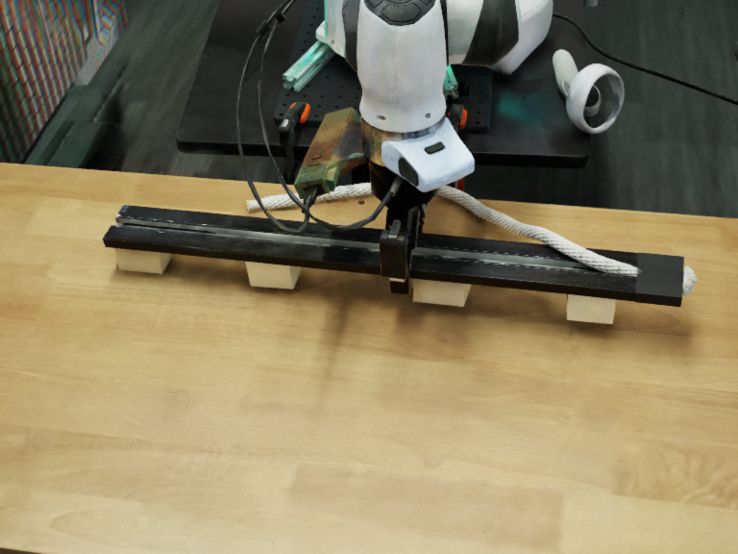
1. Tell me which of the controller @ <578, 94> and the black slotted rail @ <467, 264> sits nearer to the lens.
The black slotted rail.
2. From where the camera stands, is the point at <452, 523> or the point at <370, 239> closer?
The point at <452, 523>.
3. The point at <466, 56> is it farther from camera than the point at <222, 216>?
No.
